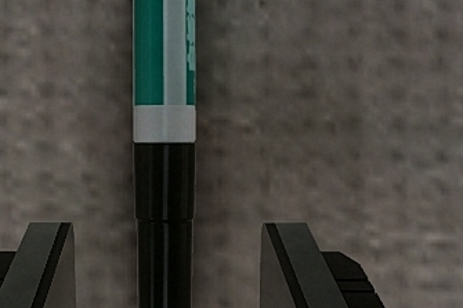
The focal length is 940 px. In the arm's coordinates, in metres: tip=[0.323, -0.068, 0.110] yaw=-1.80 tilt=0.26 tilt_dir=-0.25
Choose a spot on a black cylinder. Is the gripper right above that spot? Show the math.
Black cylinder: at (170, 174)
Spot straight below the gripper: (164, 238)
Gap right in the image ~ 0.001 m
Gap up in the image ~ 0.016 m
Image right, in the arm's axes = (cos(yaw), sin(yaw)) = (cos(-1.80), sin(-1.80)) = (-0.227, -0.974)
Image up, in the arm's axes = (-sin(yaw), cos(yaw)) = (0.974, -0.227)
Move = gap right * image right + gap up * image up = 0.001 * (-0.227, -0.974) + 0.016 * (0.974, -0.227) = (0.015, -0.005) m
Target = tip + move = (0.323, -0.068) + (0.015, -0.005) = (0.338, -0.073) m
Distance to move = sqrt(0.015**2 + (-0.005)**2) = 0.016 m
Lined up (within 0.02 m)? 0.016 < 0.02, so yes
